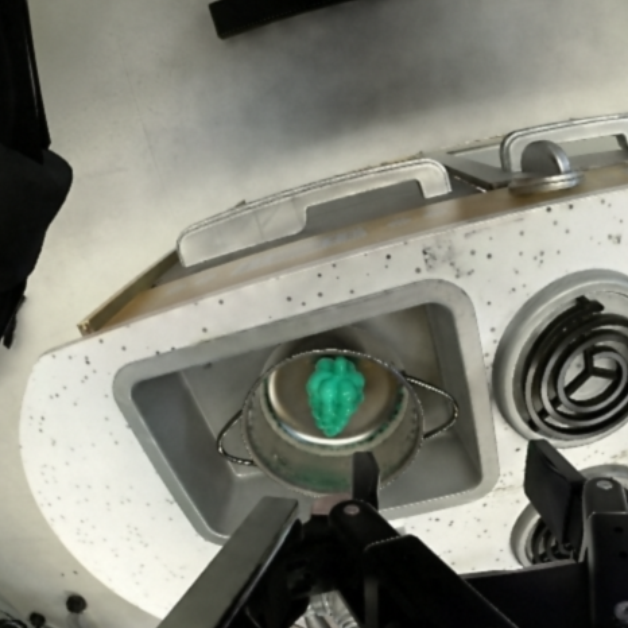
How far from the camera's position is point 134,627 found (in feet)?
4.658

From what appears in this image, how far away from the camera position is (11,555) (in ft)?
4.347

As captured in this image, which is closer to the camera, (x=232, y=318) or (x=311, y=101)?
(x=232, y=318)

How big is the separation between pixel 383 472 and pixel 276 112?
636mm

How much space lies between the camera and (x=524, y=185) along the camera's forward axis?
285 mm

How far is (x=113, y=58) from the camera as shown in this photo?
28.92 inches

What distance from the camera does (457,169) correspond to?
454mm

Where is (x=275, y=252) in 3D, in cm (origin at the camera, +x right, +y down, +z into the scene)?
(-2.9, -4.6, 35.5)

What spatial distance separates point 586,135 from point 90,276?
887mm

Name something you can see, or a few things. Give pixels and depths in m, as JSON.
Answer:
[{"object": "knob", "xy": [538, 161], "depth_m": 0.288}]

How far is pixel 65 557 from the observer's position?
4.196ft

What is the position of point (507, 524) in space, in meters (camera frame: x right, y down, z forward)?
(0.161, 0.175, 0.346)

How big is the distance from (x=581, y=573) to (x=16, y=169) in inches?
4.64

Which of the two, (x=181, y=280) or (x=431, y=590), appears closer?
(x=431, y=590)

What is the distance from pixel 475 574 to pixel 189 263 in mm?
376

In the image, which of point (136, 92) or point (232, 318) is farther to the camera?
point (136, 92)

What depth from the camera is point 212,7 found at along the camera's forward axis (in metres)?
0.666

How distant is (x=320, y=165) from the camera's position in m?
0.795
